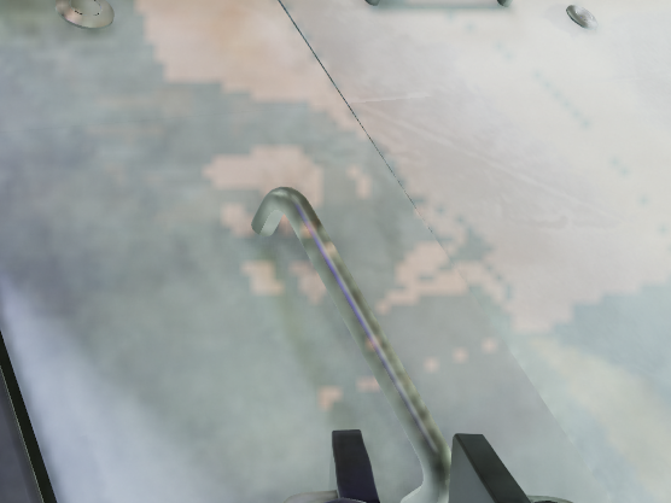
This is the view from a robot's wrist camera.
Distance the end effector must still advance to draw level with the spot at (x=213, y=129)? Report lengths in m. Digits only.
0.114
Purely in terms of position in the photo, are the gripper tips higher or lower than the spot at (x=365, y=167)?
lower
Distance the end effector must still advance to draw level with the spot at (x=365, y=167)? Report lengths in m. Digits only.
0.129
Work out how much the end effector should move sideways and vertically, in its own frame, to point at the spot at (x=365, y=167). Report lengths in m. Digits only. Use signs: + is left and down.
-0.004, -0.069
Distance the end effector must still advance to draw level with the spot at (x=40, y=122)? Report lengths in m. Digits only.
0.086
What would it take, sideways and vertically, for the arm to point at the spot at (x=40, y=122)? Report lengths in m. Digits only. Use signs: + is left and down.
0.111, -0.085
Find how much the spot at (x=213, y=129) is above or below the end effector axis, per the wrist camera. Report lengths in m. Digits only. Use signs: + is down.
-0.083
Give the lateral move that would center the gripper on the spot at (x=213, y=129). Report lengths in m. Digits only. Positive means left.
0.056
